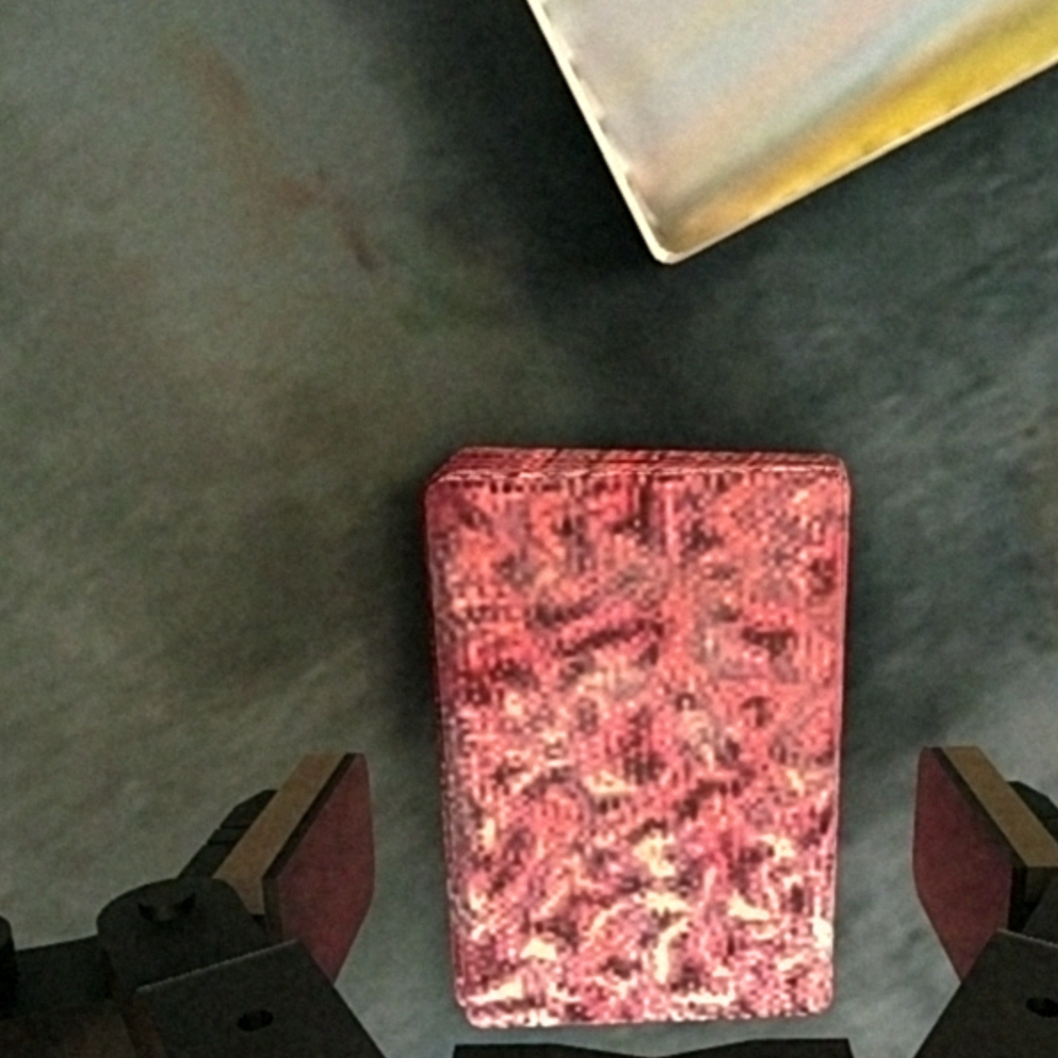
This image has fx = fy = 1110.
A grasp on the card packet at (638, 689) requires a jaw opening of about 2.3 inches.
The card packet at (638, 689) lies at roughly 6.4 inches from the camera.
